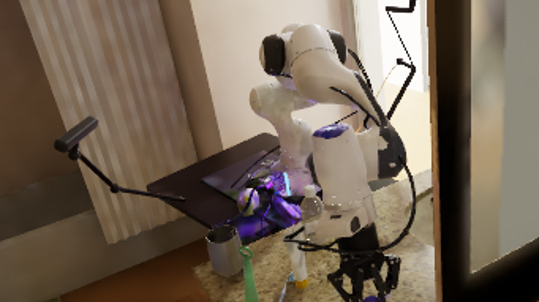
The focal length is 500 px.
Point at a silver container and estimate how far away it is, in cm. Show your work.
Location: (220, 250)
Endpoints: (219, 226), (231, 275)
Size in pixels = √((231 - 219)² + (275 - 226)²) = 50 px
Actual size ≈ 12.5 cm
Distance from the camera = focal length · actual size / size in pixels = 500 · 12.5 / 50 = 125.0 cm
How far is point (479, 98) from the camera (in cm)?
77.2
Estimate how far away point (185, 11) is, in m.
2.211
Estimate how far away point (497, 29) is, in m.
0.743
